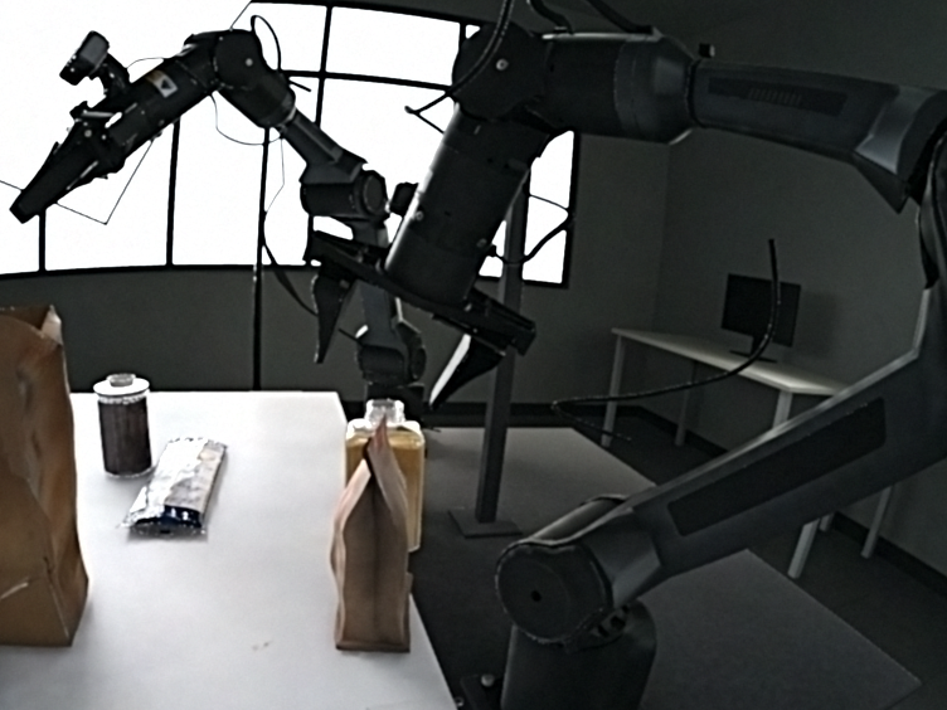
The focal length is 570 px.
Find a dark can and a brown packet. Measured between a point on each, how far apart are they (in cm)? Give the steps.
Dark can: pixel (127, 448), depth ≈ 69.1 cm
Brown packet: pixel (363, 587), depth ≈ 42.5 cm
Difference in the image plane ≈ 35.9 cm
Depth difference = 69.1 − 42.5 = 26.6 cm
Total distance = √(difference in the image plane² + depth difference²) = √(35.9² + 26.6²) = 44.7 cm
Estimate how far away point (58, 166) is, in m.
0.34
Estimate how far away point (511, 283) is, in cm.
56.7
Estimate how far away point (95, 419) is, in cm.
92.4
